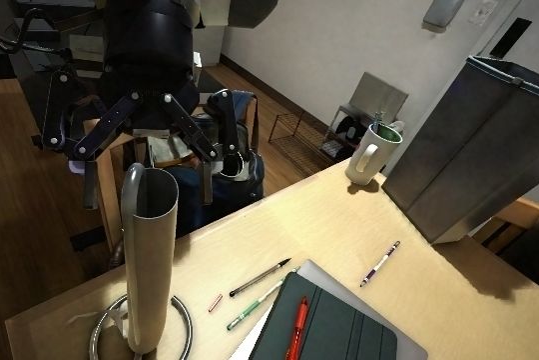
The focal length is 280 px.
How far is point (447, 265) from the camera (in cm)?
61.9
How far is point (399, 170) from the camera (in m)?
0.72
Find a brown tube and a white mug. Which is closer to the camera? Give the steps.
Brown tube: pixel (156, 287), depth: about 25.5 cm
White mug: pixel (378, 152), depth: about 69.3 cm
Compare the depths: 25.5 < 69.3
Closer: brown tube
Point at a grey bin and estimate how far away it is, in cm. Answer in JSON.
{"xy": [517, 136], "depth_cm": 48.6}
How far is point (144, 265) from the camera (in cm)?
22.3
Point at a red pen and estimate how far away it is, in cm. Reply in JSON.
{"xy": [295, 342], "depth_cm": 39.0}
